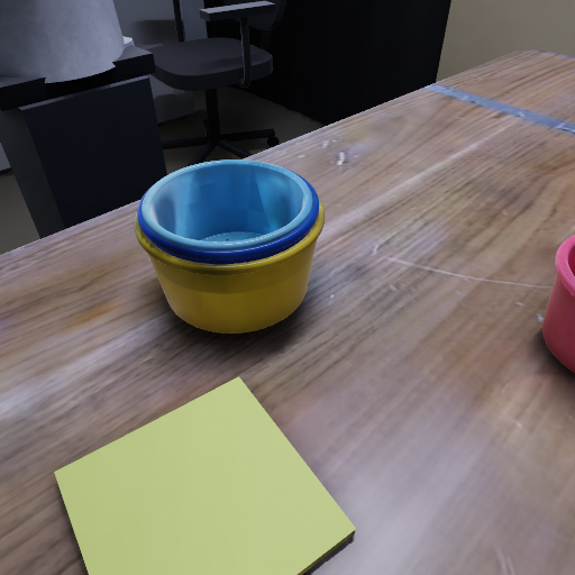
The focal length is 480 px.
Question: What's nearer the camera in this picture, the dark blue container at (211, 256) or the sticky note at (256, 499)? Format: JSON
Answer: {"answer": "sticky note"}

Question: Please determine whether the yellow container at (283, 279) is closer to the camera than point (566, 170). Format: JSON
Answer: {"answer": true}

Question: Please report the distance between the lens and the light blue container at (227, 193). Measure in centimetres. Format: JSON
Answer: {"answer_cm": 25.5}

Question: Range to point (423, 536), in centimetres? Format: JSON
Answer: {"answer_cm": 16.0}

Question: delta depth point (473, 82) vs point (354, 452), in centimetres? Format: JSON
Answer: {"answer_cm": 32.5}

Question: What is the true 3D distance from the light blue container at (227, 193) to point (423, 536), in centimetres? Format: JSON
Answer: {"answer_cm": 18.1}

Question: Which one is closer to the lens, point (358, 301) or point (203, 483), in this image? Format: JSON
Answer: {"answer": "point (203, 483)"}

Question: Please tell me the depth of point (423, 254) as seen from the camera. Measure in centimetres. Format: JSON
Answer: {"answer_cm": 27.8}

